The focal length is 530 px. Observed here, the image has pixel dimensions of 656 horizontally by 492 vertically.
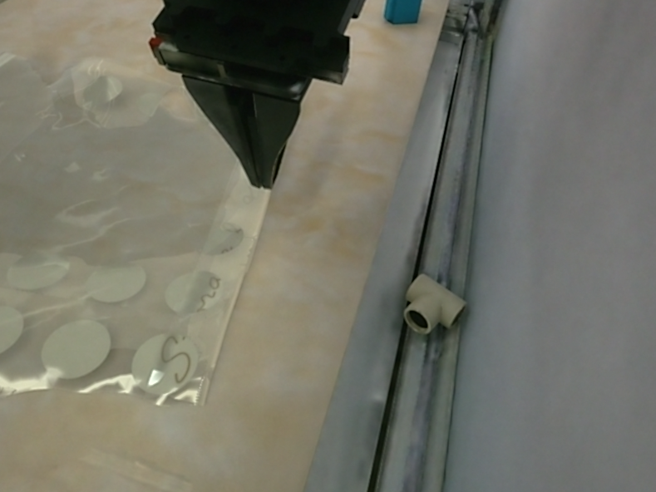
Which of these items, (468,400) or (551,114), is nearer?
(551,114)

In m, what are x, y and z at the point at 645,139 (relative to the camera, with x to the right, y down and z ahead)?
(0.076, -0.026, 0.126)

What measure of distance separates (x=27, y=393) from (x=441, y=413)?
0.660 ft

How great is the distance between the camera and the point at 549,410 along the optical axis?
5.76 inches

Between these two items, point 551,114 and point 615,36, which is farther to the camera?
point 551,114

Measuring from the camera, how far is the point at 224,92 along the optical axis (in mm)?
219

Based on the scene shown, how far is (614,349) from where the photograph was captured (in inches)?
4.56

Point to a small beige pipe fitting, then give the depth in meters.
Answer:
(426,297), 0.319 meters

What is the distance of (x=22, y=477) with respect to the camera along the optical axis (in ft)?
0.681

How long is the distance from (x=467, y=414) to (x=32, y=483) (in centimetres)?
18.6

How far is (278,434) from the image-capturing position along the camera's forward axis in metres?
0.228

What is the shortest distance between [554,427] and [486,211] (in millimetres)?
233

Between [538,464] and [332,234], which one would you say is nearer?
[538,464]

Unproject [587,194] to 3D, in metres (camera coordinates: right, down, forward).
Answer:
(0.078, -0.015, 0.158)

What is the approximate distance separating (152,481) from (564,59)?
24.9 centimetres

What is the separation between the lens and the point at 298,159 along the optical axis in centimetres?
36.2

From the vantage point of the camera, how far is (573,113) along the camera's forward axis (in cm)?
19.7

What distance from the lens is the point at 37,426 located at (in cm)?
22.1
